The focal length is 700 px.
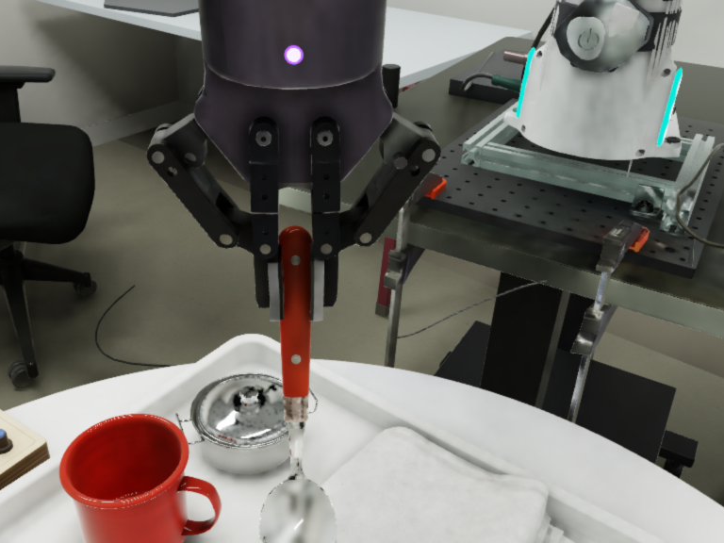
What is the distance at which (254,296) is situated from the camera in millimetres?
2178

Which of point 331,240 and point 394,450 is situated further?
point 394,450

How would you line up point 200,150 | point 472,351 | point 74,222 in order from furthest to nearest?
1. point 74,222
2. point 472,351
3. point 200,150

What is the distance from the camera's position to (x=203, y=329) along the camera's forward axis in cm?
201.4

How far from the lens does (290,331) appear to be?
35.0 centimetres

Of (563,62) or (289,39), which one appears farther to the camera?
(563,62)

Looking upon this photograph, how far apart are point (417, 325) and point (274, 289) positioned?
1.775 m

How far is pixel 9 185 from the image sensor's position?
5.723 ft

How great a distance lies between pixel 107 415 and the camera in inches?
25.76

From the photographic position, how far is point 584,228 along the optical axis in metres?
0.704

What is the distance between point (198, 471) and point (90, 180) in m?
1.471

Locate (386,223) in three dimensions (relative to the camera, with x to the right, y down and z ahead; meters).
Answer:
(0.011, -0.022, 0.324)

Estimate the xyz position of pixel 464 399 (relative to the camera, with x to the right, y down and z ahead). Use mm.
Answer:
(101, 127, 708)

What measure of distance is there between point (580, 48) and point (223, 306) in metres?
1.591

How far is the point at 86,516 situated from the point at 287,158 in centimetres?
32.5

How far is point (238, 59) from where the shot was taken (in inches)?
10.21

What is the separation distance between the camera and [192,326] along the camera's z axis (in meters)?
2.022
